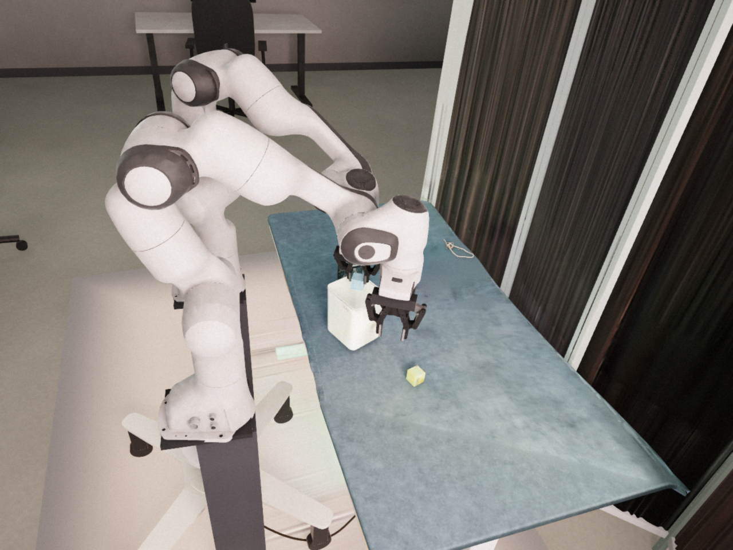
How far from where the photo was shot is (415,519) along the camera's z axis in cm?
108.9

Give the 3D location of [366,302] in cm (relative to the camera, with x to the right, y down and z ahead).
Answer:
(-0.1, 6.1, 115.1)

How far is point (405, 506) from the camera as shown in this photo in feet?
3.643

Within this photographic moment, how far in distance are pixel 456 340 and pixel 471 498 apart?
0.505m

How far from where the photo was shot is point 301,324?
5.102 feet

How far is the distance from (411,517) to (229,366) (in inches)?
19.56

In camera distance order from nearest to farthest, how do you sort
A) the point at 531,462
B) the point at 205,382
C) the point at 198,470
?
the point at 205,382, the point at 531,462, the point at 198,470

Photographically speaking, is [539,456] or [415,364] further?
[415,364]

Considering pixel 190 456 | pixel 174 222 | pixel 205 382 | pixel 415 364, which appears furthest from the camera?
pixel 190 456

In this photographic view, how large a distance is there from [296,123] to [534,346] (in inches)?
36.46

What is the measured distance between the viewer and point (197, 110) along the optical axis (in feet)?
4.254

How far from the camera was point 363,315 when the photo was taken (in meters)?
1.406

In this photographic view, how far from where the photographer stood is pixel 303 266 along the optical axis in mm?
1795

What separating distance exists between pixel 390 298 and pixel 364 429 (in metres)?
0.395

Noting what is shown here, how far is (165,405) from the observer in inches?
49.57

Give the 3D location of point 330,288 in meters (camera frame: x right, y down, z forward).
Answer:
(-0.102, 0.038, 1.466)

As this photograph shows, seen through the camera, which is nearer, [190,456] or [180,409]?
[180,409]

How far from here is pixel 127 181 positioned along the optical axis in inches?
30.92

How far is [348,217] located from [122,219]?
399 millimetres

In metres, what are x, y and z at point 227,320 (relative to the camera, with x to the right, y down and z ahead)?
(-0.264, 0.086, 0.989)

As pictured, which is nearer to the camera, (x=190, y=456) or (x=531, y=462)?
(x=531, y=462)

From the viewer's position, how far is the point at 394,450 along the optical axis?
4.011ft

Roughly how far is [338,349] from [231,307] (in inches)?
20.39
